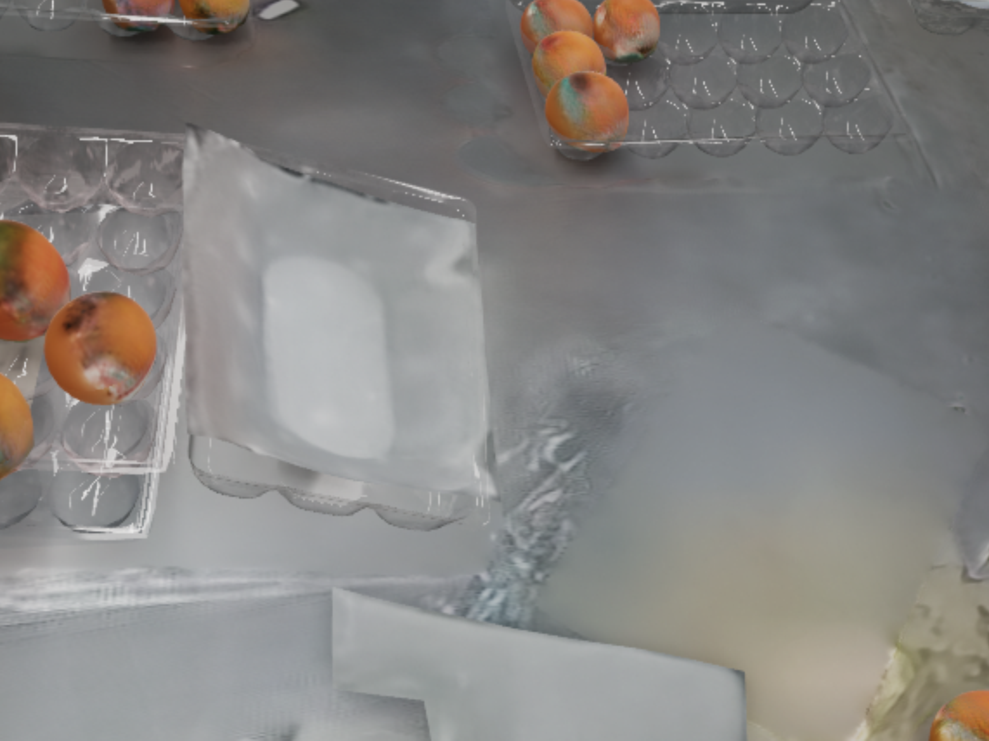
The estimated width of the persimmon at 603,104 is 4.8 cm.
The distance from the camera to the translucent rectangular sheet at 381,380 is 86.9 cm.
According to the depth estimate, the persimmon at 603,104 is 99.6 cm from the camera.
